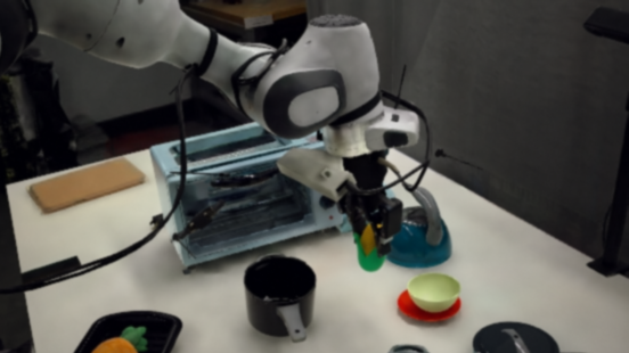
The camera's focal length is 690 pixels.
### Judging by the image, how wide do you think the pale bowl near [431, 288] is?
80 millimeters

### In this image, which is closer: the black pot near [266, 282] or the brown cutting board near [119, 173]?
The black pot

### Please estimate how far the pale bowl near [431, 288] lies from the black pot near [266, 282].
269 millimeters

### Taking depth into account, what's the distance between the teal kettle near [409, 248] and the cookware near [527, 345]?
305 millimeters

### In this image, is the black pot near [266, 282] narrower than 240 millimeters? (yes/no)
Yes

